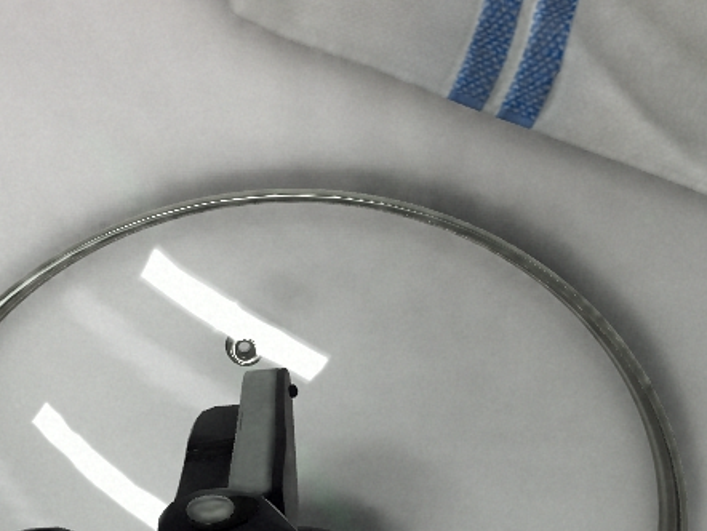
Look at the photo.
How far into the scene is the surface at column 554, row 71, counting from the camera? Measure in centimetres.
29.0 cm
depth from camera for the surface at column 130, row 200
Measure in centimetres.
30.2 cm
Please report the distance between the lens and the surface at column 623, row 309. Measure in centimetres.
32.2 cm
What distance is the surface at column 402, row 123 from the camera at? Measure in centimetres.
30.0 cm
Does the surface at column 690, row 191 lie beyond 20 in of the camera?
no
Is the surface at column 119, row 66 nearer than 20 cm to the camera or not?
no
